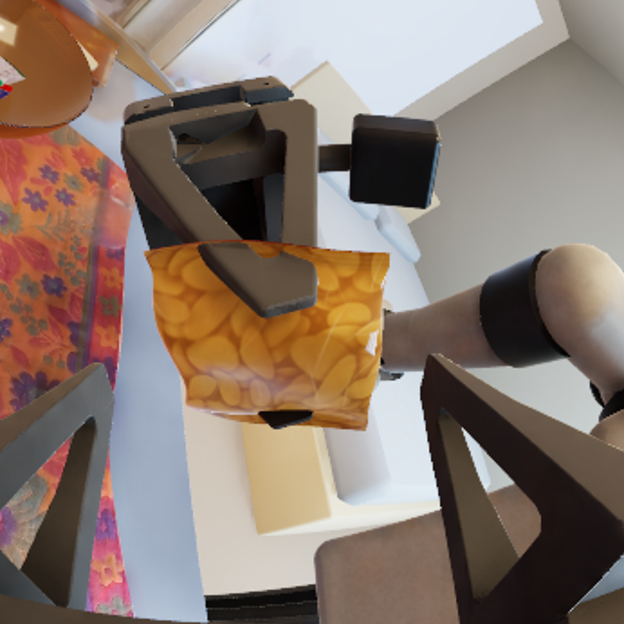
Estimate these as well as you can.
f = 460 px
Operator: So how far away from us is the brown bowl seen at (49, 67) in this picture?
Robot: 473 millimetres
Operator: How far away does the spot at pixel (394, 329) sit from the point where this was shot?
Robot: 474 millimetres
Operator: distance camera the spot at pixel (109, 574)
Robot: 310 millimetres
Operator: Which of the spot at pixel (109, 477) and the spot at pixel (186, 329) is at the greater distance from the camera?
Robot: the spot at pixel (109, 477)
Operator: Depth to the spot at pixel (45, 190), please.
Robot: 444 millimetres
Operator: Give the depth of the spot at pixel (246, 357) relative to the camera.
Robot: 122 millimetres
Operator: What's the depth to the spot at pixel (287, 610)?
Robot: 532 millimetres
